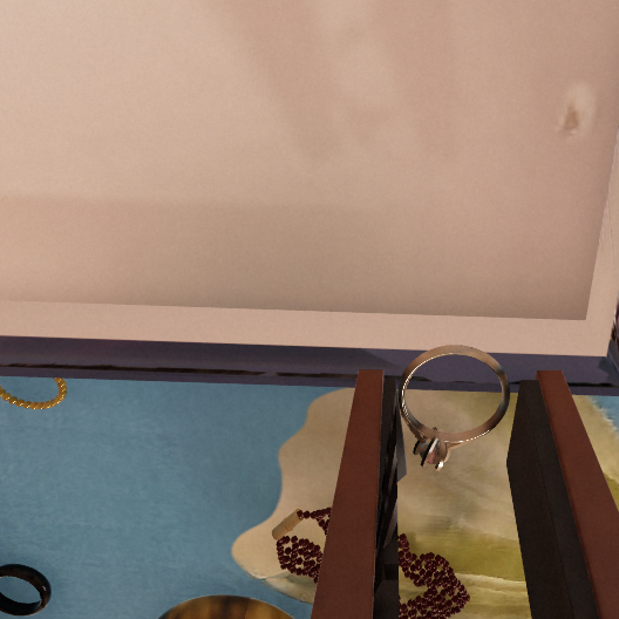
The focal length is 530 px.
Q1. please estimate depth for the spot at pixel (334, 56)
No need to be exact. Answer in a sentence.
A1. The photo places the spot at pixel (334, 56) at a depth of 12cm.

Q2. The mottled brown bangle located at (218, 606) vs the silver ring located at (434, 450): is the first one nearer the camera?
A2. Nope

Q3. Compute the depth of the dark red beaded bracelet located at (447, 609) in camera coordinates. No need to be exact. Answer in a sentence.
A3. The dark red beaded bracelet located at (447, 609) lies at roughly 20cm from the camera.

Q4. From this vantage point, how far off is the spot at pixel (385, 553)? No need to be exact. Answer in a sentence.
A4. The z-distance from the camera to the spot at pixel (385, 553) is 8cm.

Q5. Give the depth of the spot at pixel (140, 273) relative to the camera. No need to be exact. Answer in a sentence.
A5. Judging by eye, the spot at pixel (140, 273) is 16cm from the camera.

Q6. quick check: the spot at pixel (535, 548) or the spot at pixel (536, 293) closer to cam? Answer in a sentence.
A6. The nearer to the camera, of the spot at pixel (535, 548) and the spot at pixel (536, 293), is the spot at pixel (535, 548).

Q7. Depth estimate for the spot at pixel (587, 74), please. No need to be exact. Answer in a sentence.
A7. Measured from the camera, the spot at pixel (587, 74) is 11cm away.

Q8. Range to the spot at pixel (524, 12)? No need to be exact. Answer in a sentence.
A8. The estimated depth of the spot at pixel (524, 12) from the camera is 10cm.

